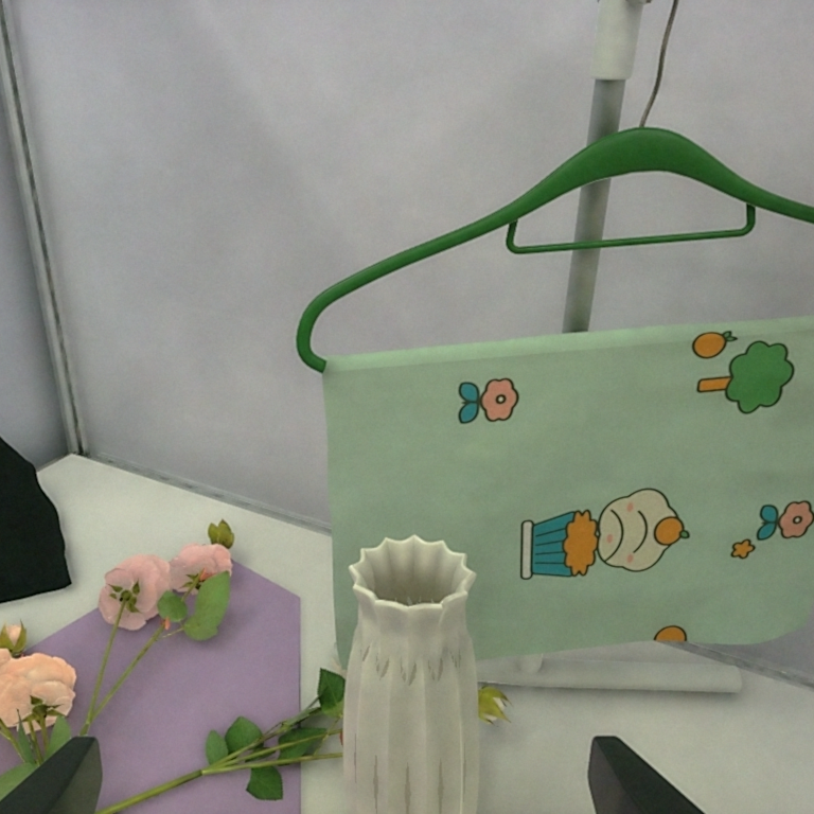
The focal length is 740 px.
> Estimate how far from the lens the spot at x=597, y=206 is.
Approx. 45.9 cm.
> Estimate how far from the lens the white ribbed vase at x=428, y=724 is.
Approx. 41.2 cm.
> Estimate how far from the lens the green clothes hanger at x=715, y=175 is.
Approx. 42.5 cm.
> Estimate how far from the lens the green printed cloth at x=595, y=490 is.
Approx. 51.5 cm.
> Estimate how far from the lens the spot at x=568, y=289 is.
Approx. 49.2 cm.
> Estimate how far from the lens the spot at x=457, y=777 is.
Approx. 43.4 cm.
> Relative to the gripper's current aim, how far over and up or down is the green clothes hanger at x=715, y=175?
Right by 21.4 cm and up by 9.4 cm.
> How far is the white ribbed vase laterally from where the fingertips are?
Right by 4.6 cm.
